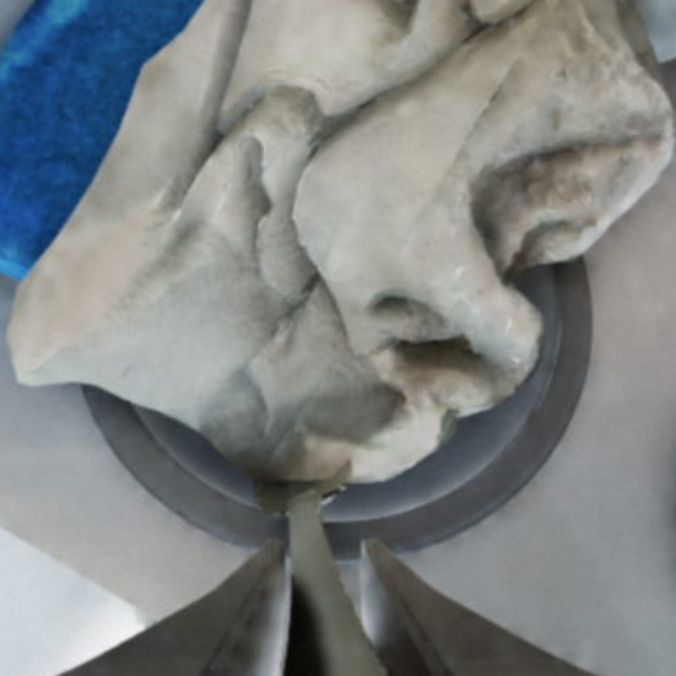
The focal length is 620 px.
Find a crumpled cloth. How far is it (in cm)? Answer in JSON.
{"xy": [519, 112], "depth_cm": 15.4}
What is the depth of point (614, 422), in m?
0.190
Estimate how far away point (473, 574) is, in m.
0.177
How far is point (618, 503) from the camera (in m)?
0.184
